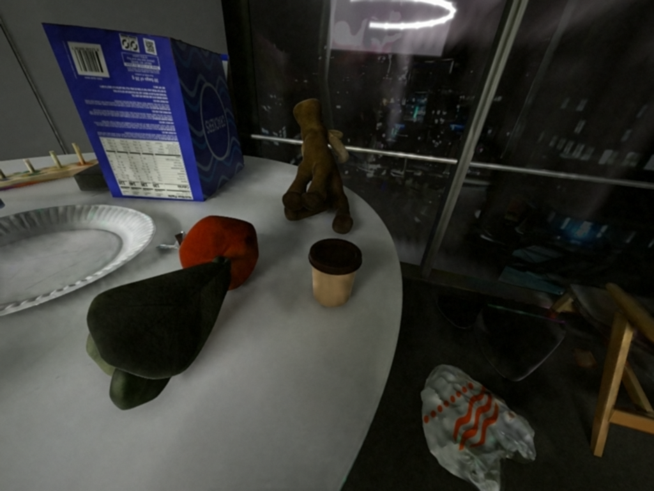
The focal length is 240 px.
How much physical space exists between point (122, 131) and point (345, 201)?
354 millimetres

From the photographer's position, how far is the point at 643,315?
3.205 feet

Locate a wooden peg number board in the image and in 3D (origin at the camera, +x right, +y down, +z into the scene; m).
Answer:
(34, 174), at (-0.552, -0.134, 0.462)

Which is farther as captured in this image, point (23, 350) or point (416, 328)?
point (416, 328)

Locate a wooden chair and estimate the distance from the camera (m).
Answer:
[625,337], 1.012 m

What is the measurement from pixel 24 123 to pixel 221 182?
0.770 metres

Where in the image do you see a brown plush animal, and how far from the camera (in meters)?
[321, 170], 0.372 meters

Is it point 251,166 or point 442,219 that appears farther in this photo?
point 442,219

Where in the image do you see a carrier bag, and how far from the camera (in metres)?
[460,426], 1.011 metres

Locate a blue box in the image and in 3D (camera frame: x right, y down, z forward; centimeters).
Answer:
(123, 100), at (-28.8, -20.5, 34.7)

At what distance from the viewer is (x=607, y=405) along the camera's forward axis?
1.032 metres

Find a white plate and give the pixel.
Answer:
(27, 252)

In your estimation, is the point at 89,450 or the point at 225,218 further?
the point at 225,218

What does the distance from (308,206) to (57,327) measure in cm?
28.0

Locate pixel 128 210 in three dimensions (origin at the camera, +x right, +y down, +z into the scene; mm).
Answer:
(-290, -52, 358)

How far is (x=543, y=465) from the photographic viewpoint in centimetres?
100.7

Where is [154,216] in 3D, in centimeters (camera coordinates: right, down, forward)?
(-27.0, -4.5, 38.3)

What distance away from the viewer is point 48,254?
0.284m

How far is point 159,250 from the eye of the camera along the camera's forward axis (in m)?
0.310

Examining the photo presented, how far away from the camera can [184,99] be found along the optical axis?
353 millimetres

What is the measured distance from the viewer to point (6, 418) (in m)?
0.154

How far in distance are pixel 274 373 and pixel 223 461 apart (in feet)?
0.186

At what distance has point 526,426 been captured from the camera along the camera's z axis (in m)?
1.026
